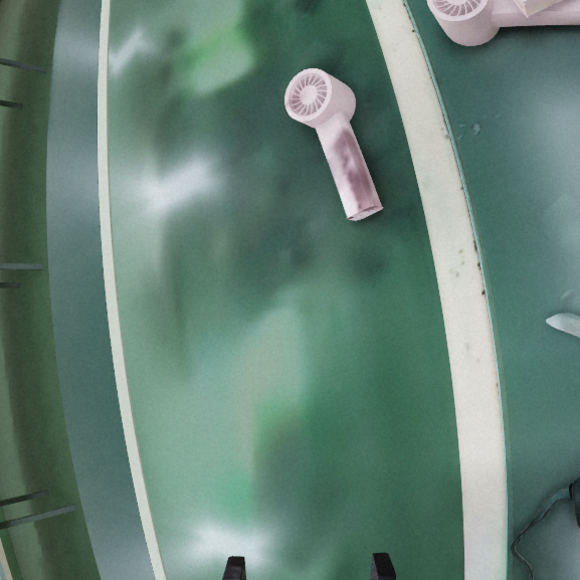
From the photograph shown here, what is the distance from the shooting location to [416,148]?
412 mm

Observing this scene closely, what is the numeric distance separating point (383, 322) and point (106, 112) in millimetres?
712

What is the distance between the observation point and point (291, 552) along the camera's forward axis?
0.51 meters

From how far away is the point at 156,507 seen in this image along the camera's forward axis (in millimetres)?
703

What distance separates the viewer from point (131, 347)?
73.6 cm

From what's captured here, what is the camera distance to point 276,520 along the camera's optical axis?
52.6cm

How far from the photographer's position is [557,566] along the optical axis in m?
0.31

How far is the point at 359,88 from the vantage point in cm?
45.4

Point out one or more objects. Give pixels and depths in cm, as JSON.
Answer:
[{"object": "black screwdriver cord", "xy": [559, 492], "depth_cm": 30.0}]

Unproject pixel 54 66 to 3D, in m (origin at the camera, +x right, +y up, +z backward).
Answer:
(-0.659, 0.643, -1.048)

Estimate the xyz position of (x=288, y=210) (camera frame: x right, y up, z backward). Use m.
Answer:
(-0.001, 0.092, -0.516)

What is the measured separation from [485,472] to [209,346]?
0.39m

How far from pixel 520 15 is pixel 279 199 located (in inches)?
13.13

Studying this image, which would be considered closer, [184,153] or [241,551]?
[241,551]

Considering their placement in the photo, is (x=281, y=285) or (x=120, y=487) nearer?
(x=281, y=285)

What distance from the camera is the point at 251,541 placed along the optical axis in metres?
0.56

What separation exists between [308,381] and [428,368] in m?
0.15

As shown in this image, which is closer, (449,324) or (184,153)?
(449,324)
